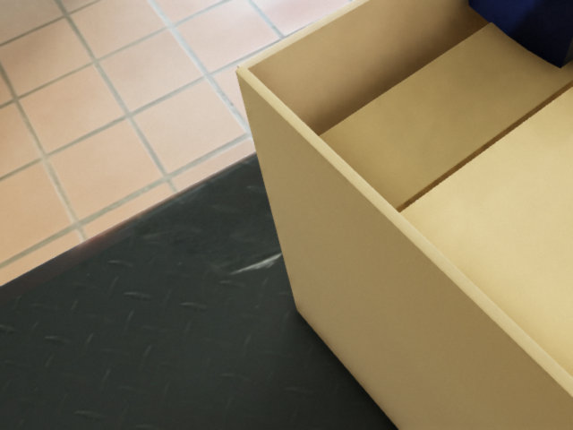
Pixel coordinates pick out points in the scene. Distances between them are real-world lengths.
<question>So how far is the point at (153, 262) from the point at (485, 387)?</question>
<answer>31.6 centimeters</answer>
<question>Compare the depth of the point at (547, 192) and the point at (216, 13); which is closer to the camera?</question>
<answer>the point at (547, 192)</answer>
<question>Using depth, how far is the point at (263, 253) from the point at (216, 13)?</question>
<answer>175.7 centimeters</answer>
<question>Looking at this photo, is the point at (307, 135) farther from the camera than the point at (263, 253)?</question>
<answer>nope</answer>
